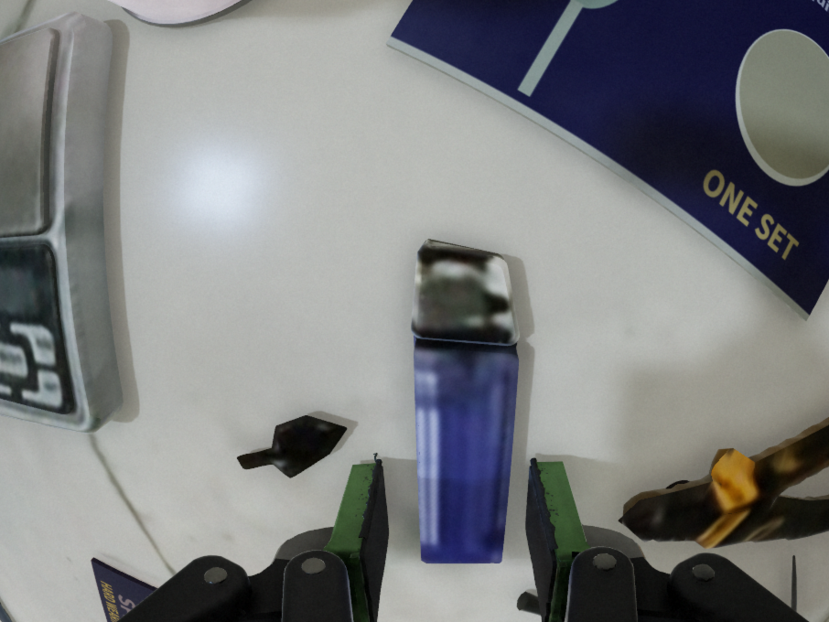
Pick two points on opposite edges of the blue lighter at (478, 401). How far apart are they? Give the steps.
Actual size ≈ 2.3 cm
Edges: (414, 401), (516, 401)
Size in pixels = 516 − 414 = 102 px
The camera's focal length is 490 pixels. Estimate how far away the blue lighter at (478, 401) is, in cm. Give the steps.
Distance = focal length × actual size / size in pixels = 490 × 2.3 / 102 = 11.0 cm
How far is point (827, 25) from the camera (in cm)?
8.8
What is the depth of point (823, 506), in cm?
12.2
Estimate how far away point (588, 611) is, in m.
0.068
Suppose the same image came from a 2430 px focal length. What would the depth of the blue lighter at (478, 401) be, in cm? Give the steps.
Distance = focal length × actual size / size in pixels = 2430 × 2.3 / 102 = 54.8 cm
